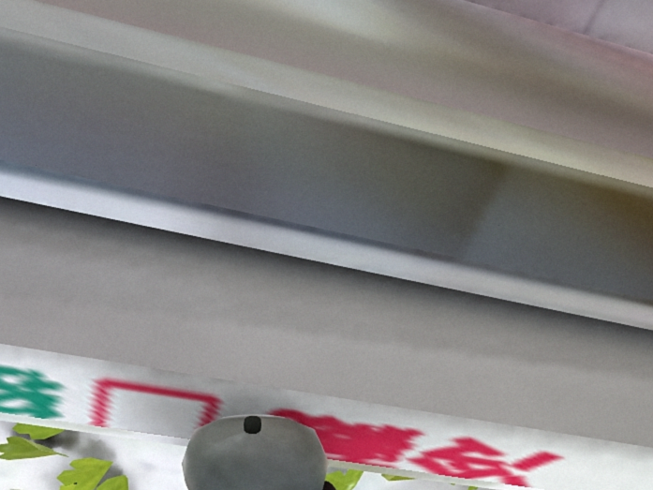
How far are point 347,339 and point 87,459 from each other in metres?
0.086

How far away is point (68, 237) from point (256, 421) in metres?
0.059

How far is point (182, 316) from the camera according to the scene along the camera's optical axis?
0.089m

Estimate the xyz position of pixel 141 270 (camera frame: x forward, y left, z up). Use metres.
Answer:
(0.094, 0.037, -0.005)

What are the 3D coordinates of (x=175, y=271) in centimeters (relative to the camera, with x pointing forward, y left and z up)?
(9.7, 3.1, -0.5)

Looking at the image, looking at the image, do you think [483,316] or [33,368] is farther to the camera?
[483,316]

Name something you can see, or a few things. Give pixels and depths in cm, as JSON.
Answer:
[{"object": "knife", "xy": [228, 470], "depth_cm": 5.8}]

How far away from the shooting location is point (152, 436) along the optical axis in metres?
0.102

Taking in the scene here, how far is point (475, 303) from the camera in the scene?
0.123 meters

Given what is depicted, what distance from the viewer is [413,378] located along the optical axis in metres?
0.096

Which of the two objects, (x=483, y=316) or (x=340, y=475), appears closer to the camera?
(x=483, y=316)

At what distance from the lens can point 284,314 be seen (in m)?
0.098

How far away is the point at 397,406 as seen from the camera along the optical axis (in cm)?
8.9

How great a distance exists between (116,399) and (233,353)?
20 millimetres

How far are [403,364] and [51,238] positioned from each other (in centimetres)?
7.4

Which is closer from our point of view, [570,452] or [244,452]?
[244,452]

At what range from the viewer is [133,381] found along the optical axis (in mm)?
77

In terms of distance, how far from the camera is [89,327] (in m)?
0.080
